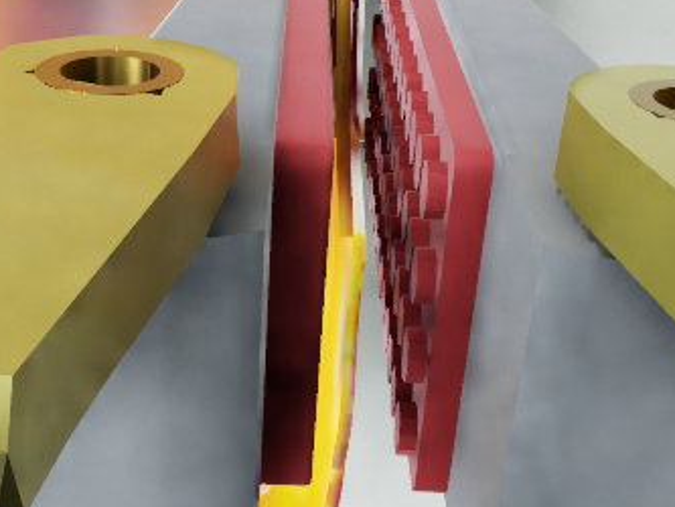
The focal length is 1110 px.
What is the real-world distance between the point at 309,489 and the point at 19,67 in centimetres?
8.3

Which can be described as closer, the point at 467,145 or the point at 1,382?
the point at 1,382

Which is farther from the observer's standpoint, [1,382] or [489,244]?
[489,244]

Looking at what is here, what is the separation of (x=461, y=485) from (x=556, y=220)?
0.020 m

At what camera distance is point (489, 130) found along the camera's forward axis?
0.188ft

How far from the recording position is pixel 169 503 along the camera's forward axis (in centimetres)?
4.8

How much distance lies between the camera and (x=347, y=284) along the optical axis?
11.7cm

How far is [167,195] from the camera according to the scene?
0.115 feet

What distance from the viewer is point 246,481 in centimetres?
4.8

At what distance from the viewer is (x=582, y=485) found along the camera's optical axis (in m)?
0.048

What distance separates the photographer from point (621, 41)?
0.419 ft

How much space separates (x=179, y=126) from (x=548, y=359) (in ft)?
0.058

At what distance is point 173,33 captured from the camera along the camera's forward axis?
0.068 m

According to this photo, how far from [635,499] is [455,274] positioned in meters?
0.015

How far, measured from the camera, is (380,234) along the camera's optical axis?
3.40 inches

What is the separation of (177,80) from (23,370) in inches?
0.84

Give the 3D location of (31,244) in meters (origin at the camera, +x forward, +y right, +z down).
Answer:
(0.030, -0.008, 0.000)

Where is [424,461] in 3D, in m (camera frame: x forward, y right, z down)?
(0.063, 0.005, 0.012)

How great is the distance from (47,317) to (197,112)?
16 millimetres

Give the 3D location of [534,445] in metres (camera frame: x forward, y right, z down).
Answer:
(0.047, 0.008, 0.008)
